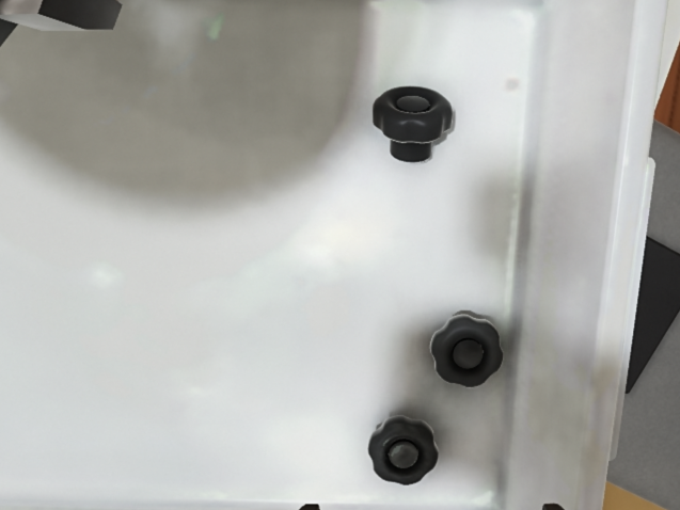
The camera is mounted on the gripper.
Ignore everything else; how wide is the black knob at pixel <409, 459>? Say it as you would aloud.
Three centimetres
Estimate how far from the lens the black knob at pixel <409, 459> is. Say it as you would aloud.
Thirty-two centimetres
